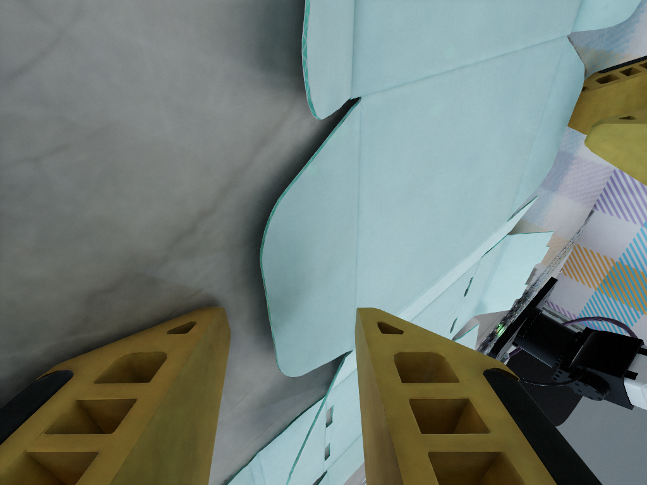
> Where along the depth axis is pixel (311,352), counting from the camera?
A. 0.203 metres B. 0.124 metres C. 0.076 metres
B
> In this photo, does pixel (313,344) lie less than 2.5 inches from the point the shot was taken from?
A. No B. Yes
A
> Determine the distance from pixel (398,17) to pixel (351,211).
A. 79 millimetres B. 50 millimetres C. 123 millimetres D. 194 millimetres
B
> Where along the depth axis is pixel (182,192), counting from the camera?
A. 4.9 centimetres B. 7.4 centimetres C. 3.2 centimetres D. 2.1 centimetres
B
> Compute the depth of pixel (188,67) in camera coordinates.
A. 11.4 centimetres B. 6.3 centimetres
B
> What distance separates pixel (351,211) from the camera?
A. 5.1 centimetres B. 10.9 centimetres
B
